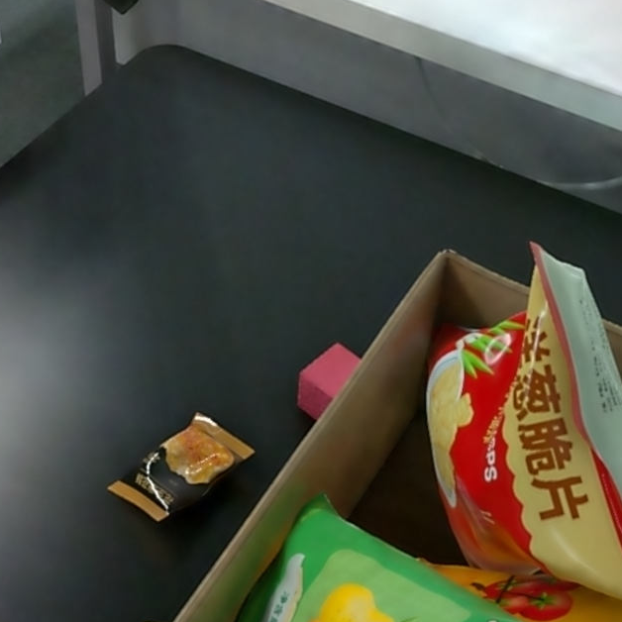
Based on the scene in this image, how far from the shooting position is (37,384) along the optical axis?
750mm

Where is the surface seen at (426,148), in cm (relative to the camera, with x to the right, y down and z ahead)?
(9.5, -13.4, 93.8)

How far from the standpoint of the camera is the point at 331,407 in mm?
565

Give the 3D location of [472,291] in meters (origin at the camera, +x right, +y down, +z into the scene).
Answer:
(0.091, -0.011, 0.647)

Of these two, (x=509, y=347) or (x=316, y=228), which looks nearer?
(x=509, y=347)

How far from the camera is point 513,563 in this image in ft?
1.85

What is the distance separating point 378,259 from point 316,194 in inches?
3.30

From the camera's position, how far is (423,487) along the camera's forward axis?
0.70 metres

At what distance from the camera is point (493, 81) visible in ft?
3.05

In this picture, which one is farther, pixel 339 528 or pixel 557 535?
pixel 339 528

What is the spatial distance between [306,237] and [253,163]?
94 millimetres

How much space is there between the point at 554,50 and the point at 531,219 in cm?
14.2

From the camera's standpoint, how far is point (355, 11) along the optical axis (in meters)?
0.95

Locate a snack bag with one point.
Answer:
(587, 470)

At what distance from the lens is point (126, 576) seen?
66.0cm

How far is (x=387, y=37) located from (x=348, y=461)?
1.486 ft

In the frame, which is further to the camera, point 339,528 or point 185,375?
point 185,375

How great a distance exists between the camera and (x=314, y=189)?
896 mm
